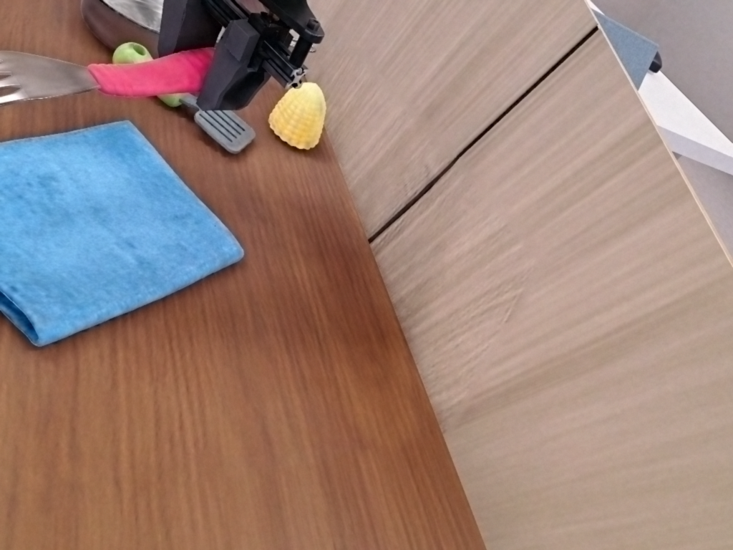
<question>What's the camera depth reading for the spot at pixel (406, 162)?
a: 30.2 in
b: 14.1 in</question>
<answer>b: 14.1 in</answer>
<question>From this vantage point, how far off is the spot at pixel (604, 367)?
a: 9.1 in
b: 19.2 in
c: 13.3 in</question>
<answer>a: 9.1 in</answer>
<question>Depth estimate for the spot at pixel (167, 361), please.
a: 4.6 in
b: 10.0 in</question>
<answer>b: 10.0 in</answer>
